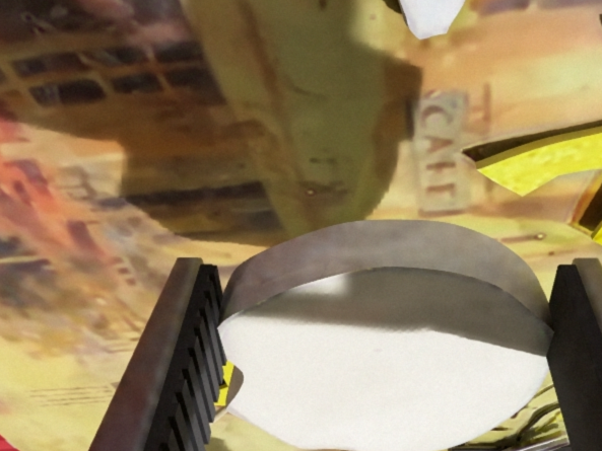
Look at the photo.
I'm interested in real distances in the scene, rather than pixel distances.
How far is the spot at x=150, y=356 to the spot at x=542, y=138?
Roughly 110 millimeters
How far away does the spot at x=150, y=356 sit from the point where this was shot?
Roughly 101 millimeters
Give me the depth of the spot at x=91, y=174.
Roughly 180 millimeters
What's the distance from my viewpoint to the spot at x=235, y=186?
Roughly 179 millimeters
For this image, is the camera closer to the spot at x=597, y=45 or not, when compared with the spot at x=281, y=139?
Yes
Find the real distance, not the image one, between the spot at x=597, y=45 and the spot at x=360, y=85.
Roughly 54 millimeters
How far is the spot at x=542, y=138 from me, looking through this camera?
Roughly 158 millimeters
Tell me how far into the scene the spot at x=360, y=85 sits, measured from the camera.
Roughly 151 millimeters
